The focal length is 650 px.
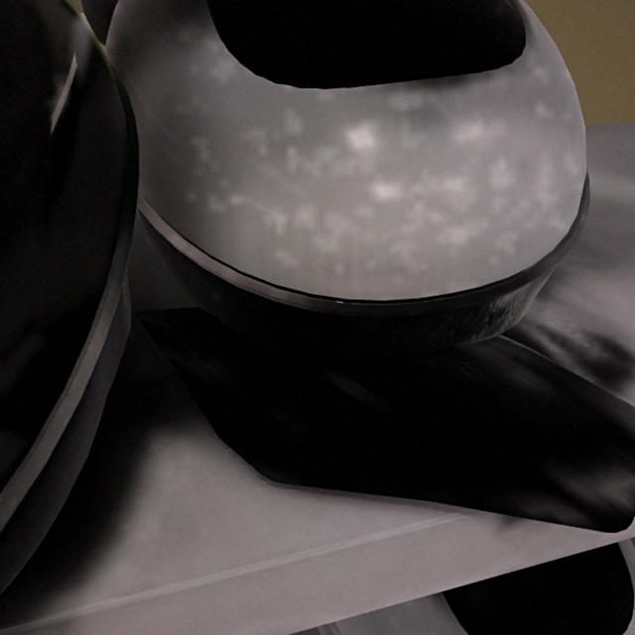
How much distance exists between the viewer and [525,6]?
1.295ft

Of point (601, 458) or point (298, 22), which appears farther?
point (298, 22)

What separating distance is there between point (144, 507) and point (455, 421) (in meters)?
0.15

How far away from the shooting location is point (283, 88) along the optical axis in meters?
0.32

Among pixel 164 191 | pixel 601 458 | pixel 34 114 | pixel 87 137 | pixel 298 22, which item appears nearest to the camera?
pixel 34 114

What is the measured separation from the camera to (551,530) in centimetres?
30.3

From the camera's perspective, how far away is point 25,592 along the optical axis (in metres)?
0.25

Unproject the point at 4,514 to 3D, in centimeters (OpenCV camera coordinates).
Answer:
(-9.7, 6.1, 20.0)

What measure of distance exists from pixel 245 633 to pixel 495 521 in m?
0.12

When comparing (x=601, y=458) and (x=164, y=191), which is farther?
(x=164, y=191)

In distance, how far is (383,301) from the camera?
1.063 feet

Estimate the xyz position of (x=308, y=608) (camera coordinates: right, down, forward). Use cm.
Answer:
(-0.4, 12.6, 27.9)

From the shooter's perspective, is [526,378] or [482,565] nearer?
[482,565]

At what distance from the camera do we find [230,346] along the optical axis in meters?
0.37

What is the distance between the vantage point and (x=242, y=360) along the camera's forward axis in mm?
361

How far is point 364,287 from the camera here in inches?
12.48

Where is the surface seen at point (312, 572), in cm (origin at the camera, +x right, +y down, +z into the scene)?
(-0.2, 10.6, 26.9)

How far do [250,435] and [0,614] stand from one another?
4.93 inches

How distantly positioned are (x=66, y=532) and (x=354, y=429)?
0.14m

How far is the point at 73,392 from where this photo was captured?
0.23 m

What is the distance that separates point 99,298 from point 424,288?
6.02 inches

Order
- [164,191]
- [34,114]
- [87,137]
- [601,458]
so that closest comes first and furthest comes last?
1. [34,114]
2. [87,137]
3. [601,458]
4. [164,191]

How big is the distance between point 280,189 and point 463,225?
0.09 m
